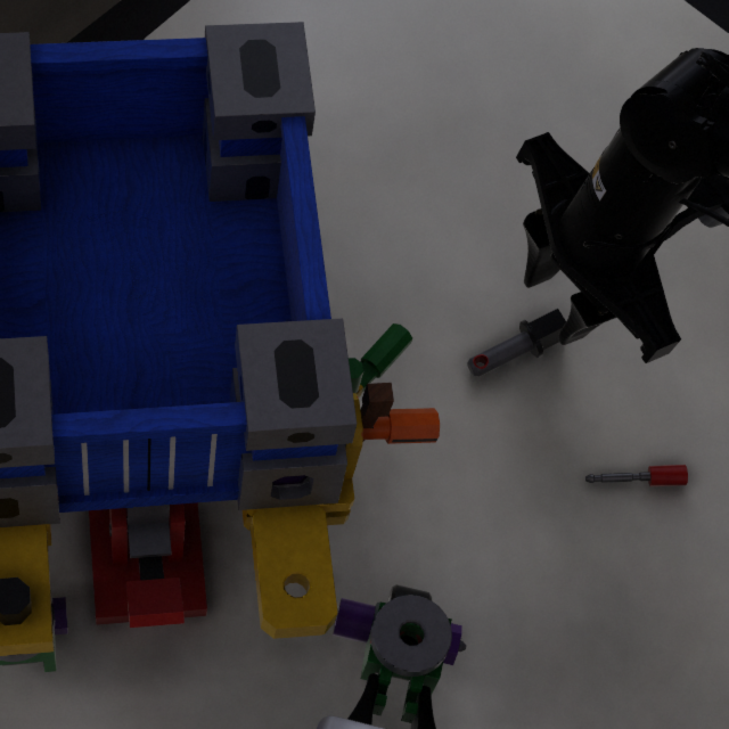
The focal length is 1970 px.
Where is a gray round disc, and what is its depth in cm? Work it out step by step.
Location: (418, 660)
Edge pixels: (374, 617), (446, 653)
Apparent span = √((446 - 374)² + (653 - 617)²) = 80 px
Actual span ≈ 4.7 cm
Distance = focal length × actual span / apparent span = 1970 × 4.7 / 80 = 115.7 cm
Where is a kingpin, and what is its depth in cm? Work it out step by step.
Location: (533, 335)
Edge pixels: (479, 377), (562, 316)
Apparent span = √((562 - 479)² + (377 - 316)²) = 103 px
Actual span ≈ 7.0 cm
Distance = focal length × actual span / apparent span = 1970 × 7.0 / 103 = 133.9 cm
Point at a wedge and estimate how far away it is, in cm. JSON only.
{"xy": [378, 402], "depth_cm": 112.4}
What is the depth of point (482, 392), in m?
1.35
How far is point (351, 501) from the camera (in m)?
1.19
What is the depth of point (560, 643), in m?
1.28
